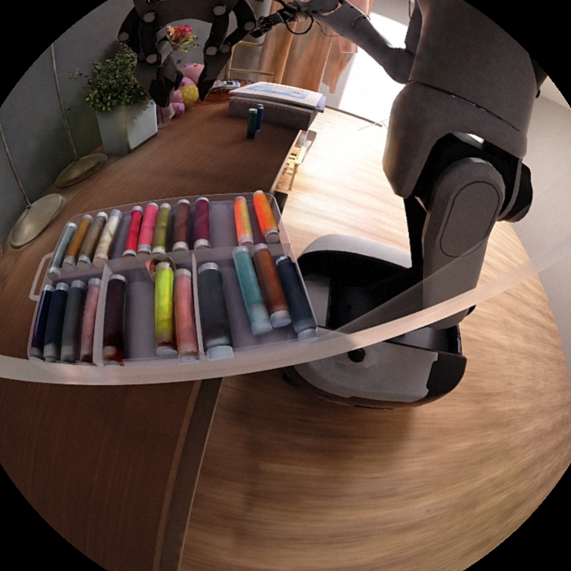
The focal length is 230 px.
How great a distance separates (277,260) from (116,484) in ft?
0.716

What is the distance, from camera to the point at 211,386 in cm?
16.9

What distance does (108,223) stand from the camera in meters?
0.161

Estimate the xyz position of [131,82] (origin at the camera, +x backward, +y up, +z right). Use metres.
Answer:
(-0.188, 0.295, -0.224)

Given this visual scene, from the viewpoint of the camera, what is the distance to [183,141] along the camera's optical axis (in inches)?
13.57

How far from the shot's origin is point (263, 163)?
0.331 meters

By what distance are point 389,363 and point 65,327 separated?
0.656m

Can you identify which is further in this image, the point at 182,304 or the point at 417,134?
the point at 417,134

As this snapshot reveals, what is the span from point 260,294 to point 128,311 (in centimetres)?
9.7

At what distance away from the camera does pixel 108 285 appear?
0.131 meters

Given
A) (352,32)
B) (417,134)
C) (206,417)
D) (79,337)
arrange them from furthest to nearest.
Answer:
(352,32) → (417,134) → (206,417) → (79,337)

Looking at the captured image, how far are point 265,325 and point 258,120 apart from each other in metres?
0.431

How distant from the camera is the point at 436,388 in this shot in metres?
0.558

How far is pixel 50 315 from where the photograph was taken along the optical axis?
10.6 cm

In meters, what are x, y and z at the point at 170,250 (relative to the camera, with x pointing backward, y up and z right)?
(-0.173, 0.028, -0.094)

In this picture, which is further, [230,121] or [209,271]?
[230,121]

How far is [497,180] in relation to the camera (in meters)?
0.208
